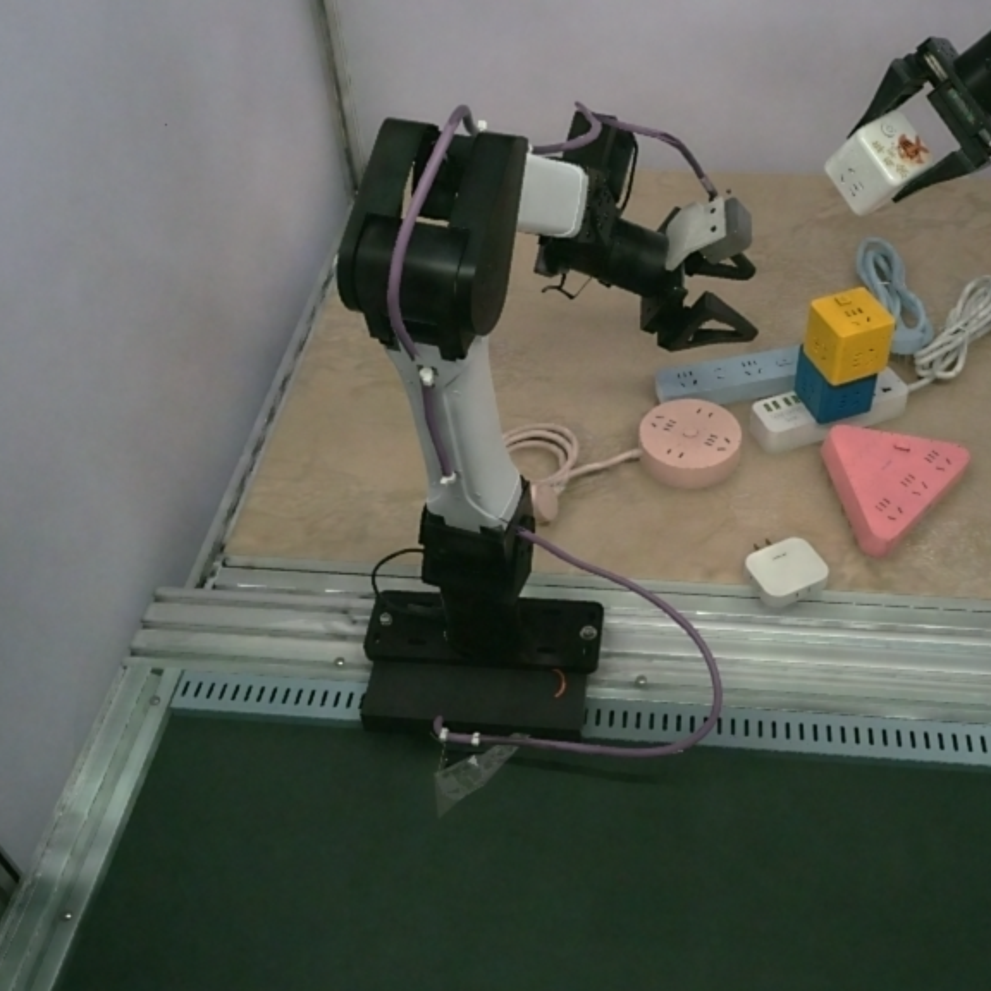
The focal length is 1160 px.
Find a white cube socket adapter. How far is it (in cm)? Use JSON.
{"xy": [902, 153], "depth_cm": 95.2}
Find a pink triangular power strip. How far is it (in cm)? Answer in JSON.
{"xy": [883, 487], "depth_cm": 107.7}
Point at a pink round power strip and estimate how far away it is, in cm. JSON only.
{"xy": [682, 434], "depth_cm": 114.6}
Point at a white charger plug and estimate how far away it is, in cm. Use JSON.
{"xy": [797, 561], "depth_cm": 104.5}
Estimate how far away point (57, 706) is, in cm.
91.5
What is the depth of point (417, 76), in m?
1.490
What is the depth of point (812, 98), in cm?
145.8
